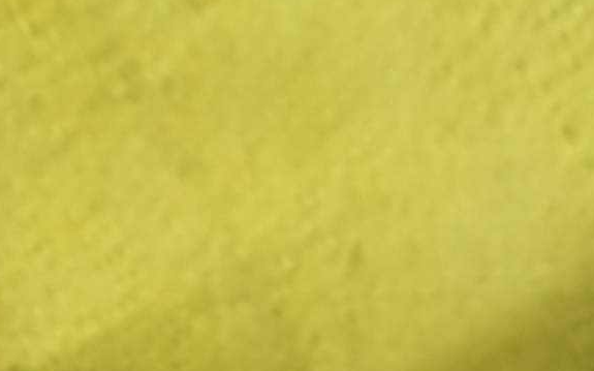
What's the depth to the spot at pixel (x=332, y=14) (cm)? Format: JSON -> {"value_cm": 10.4}
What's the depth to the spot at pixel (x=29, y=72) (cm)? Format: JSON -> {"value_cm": 10.7}
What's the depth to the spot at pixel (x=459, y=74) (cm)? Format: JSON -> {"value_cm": 10.5}
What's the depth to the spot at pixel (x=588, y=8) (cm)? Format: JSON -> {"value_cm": 10.2}
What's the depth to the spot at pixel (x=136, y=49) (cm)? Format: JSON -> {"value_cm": 10.6}
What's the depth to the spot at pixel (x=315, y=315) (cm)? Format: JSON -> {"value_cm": 11.1}
